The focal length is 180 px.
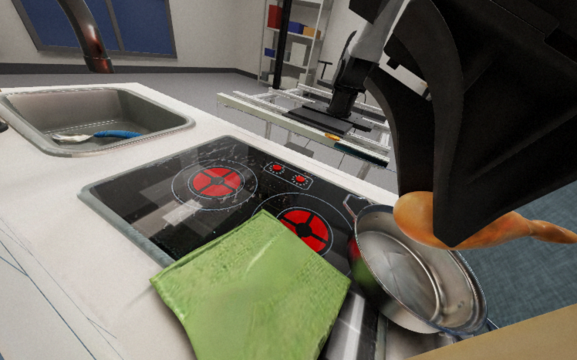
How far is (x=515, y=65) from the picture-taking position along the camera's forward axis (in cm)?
7.3

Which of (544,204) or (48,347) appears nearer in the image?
(48,347)

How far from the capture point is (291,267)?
0.14 m

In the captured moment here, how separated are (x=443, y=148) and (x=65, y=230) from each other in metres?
0.26

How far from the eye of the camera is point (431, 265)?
0.556ft

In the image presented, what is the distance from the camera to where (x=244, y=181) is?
0.715ft

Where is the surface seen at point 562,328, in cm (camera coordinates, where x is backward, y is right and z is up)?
(-5.3, 8.1, -4.4)

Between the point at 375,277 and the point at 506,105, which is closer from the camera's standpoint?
the point at 506,105

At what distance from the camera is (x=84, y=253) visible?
0.13 metres

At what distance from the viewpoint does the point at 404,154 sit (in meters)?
0.14

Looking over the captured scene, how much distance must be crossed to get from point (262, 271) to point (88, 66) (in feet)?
1.03

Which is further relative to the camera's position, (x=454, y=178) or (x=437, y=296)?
(x=437, y=296)

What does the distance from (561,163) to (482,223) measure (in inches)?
1.53

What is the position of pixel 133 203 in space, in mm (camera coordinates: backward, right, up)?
(-165, -141, -21)

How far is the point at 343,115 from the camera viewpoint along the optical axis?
0.47 meters

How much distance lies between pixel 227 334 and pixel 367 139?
438 millimetres

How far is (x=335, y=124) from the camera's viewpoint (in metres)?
0.43
